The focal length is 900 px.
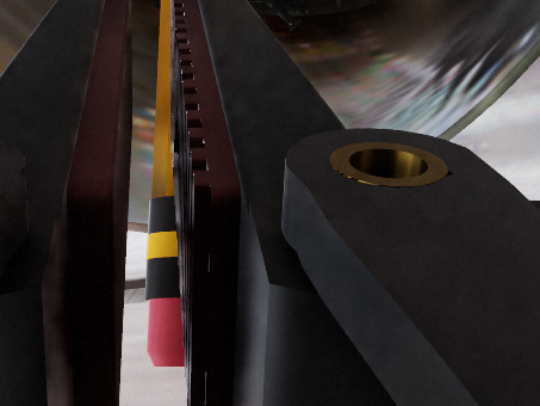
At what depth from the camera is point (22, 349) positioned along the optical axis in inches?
1.75

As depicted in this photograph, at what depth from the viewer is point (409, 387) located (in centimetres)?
3.5

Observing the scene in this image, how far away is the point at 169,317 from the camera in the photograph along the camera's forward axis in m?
0.120

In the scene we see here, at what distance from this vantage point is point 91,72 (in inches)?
3.15

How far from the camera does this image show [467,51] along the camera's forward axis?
161 millimetres

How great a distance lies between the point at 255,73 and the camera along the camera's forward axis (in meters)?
0.078

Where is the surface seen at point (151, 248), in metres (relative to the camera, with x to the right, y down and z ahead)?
(-0.016, 0.006, 0.122)

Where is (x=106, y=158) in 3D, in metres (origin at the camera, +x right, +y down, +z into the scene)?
(-0.011, -0.003, 0.062)

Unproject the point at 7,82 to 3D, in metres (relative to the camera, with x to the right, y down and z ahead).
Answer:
(-0.022, -0.010, 0.073)

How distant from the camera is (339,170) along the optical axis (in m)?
0.047

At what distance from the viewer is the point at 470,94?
0.138m

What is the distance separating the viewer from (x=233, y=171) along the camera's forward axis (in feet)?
0.199
